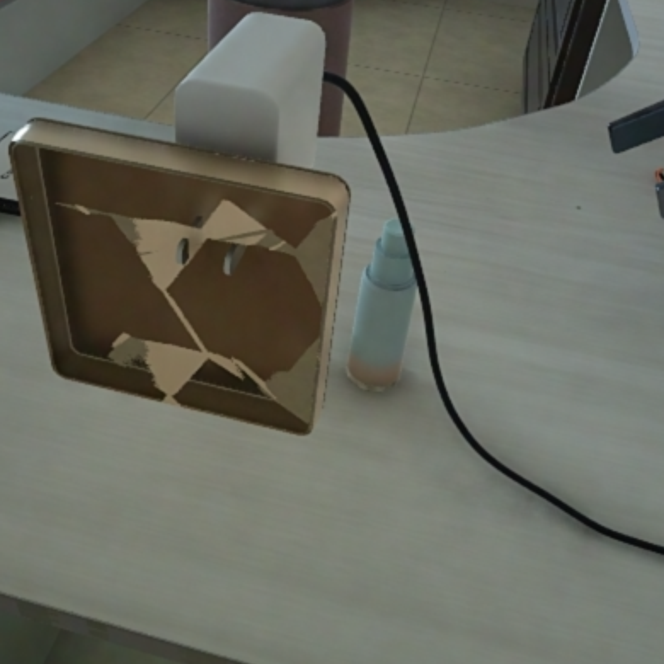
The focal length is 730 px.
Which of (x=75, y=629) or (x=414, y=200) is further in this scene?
(x=414, y=200)

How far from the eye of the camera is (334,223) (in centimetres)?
17.4

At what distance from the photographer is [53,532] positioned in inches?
14.81

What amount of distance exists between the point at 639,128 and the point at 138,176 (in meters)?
0.386

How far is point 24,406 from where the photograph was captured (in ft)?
1.414

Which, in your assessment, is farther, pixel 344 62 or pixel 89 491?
pixel 344 62

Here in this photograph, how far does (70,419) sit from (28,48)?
219.4cm

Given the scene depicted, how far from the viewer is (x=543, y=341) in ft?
1.688

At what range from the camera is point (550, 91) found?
1783 millimetres

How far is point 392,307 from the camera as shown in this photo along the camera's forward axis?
41.8cm

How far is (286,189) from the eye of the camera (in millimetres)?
170

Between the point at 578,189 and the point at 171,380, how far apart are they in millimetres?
543

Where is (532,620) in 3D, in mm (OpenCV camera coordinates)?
(96, 137, 369)

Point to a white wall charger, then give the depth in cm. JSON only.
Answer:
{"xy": [240, 84], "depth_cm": 16.9}

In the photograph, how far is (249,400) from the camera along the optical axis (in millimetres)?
235

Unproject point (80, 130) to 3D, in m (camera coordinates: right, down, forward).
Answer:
(-0.063, -0.051, 0.180)

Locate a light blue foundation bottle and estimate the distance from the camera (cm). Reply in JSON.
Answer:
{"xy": [394, 283], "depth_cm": 41.1}

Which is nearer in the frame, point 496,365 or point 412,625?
point 412,625

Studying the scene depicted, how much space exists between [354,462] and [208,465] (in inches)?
3.23

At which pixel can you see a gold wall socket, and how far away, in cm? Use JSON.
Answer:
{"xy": [157, 349], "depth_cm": 21.6}
